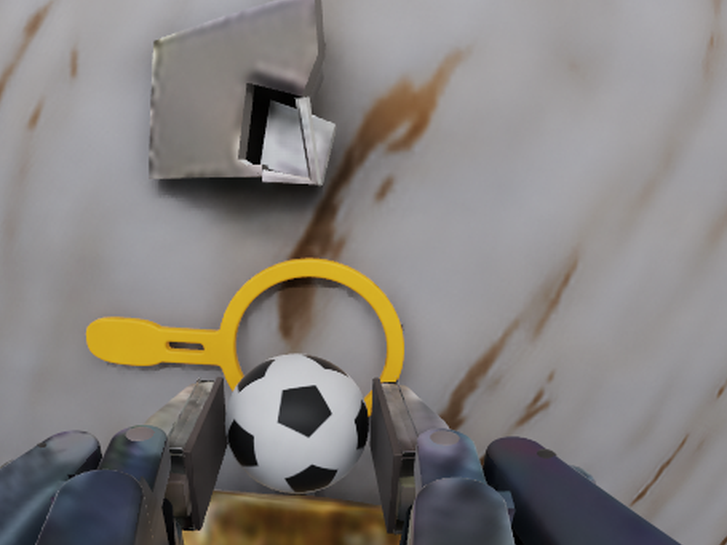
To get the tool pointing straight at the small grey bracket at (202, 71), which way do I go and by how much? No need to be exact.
left 3 cm, then up 9 cm
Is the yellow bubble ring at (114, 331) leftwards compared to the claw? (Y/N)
Y
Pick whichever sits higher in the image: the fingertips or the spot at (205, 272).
the spot at (205, 272)
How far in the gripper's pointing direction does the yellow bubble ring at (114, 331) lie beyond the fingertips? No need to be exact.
around 4 cm
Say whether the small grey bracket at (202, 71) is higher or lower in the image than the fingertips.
higher
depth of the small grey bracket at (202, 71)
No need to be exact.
around 14 cm
